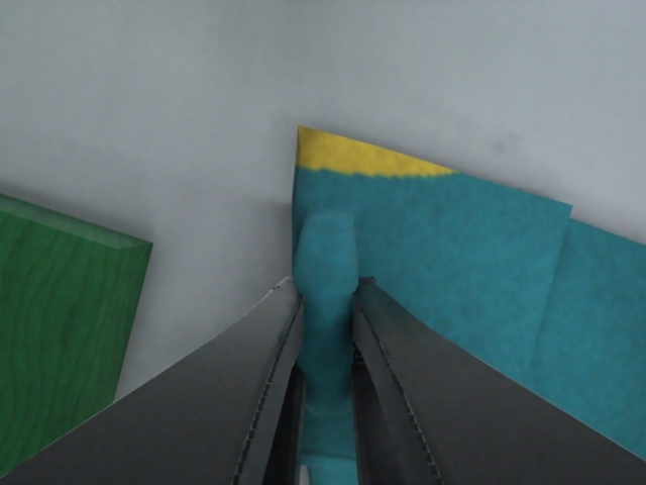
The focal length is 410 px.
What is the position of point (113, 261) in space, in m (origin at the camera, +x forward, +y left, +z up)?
(0.116, 0.059, -0.005)

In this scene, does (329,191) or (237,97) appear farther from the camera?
(237,97)

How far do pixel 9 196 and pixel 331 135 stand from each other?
0.115 m

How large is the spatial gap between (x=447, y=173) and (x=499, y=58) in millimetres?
42

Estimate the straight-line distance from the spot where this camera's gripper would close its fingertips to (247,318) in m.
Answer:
0.032

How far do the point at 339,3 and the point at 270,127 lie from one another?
0.042 metres

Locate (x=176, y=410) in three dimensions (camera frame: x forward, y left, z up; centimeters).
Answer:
(3.5, 1.3, -1.4)

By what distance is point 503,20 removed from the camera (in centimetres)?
11.9

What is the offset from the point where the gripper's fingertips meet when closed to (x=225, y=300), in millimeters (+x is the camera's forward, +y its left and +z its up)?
(46, 33, -6)

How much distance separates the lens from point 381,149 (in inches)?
3.99

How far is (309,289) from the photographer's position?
2.94 inches

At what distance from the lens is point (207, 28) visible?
0.421 ft

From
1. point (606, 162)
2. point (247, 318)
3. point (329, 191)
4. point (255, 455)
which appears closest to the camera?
point (255, 455)

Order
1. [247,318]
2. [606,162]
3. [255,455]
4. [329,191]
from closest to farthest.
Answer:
[255,455], [247,318], [329,191], [606,162]

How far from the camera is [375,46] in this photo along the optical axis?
123 mm

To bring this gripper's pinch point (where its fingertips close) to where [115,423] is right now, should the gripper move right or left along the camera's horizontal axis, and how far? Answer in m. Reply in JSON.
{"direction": "left", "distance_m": 0.018}

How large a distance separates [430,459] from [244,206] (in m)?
0.110

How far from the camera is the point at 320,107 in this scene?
12.7 centimetres

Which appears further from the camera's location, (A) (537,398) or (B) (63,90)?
(B) (63,90)

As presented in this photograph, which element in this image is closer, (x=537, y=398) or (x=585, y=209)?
(x=537, y=398)

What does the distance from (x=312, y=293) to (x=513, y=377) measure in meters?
0.072

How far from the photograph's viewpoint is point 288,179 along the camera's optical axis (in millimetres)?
129

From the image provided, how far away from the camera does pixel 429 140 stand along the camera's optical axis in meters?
0.124

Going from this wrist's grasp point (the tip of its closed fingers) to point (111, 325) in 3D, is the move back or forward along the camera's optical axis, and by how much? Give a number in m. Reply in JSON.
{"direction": "forward", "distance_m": 0.036}

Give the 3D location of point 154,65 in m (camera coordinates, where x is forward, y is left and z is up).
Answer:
(0.131, 0.053, 0.056)

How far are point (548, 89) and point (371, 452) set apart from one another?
10.9 centimetres

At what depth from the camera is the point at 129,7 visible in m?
0.130
